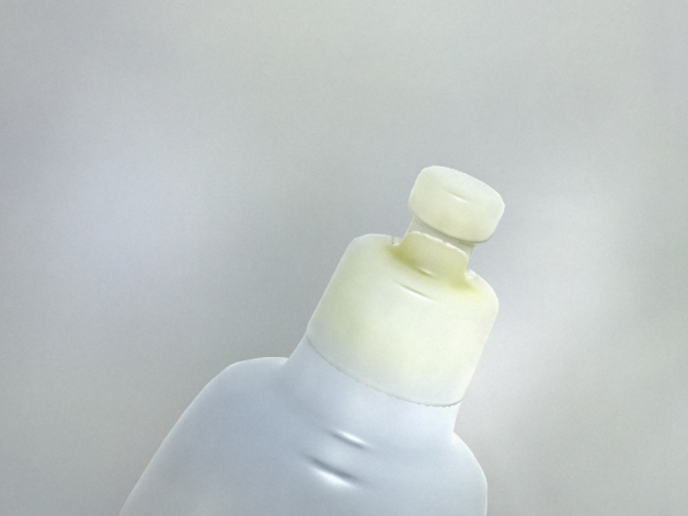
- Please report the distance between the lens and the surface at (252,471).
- 509 millimetres.
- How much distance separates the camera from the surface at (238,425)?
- 513 millimetres.
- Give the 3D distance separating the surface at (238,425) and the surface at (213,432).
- 5 millimetres.
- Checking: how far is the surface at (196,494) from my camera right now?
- 514 millimetres.
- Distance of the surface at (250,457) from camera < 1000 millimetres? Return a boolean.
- True
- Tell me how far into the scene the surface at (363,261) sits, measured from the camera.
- 510 millimetres.
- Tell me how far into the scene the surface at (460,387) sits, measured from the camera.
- 516 millimetres.
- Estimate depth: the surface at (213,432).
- 515 millimetres.
